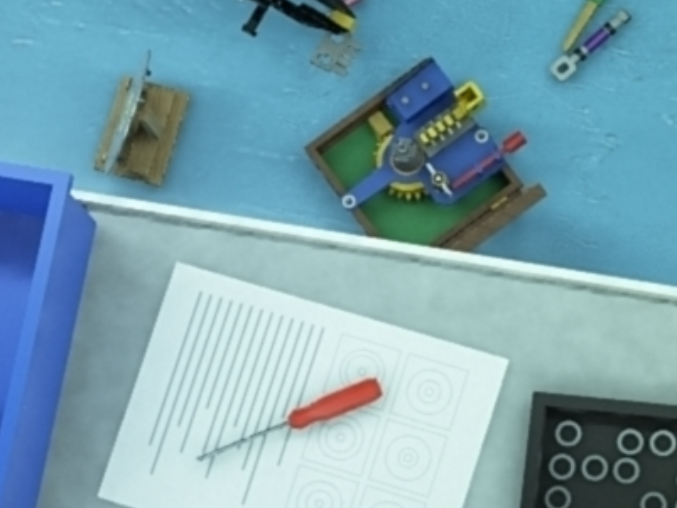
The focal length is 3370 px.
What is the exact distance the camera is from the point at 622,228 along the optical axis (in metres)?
3.295

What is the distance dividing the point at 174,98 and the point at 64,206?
0.654 metres

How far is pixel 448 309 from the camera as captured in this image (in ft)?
9.247

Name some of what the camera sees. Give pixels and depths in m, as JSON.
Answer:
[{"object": "comb", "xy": [343, 48], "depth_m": 3.277}]

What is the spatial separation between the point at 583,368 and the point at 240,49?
734 millimetres

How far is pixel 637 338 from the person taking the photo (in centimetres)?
279.1

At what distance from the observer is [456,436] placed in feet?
9.158

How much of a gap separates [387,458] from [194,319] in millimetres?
204

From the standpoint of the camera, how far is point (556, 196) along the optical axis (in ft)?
10.864

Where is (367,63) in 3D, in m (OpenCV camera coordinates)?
(0.029, -0.191, 3.368)

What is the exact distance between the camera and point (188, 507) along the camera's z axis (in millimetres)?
2809

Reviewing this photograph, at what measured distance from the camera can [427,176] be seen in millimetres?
3283

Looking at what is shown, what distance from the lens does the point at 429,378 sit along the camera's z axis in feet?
9.203

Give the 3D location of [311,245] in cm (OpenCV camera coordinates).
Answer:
(-2.3, -0.7, 284.7)

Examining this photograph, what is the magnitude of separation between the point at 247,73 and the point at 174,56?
77 mm
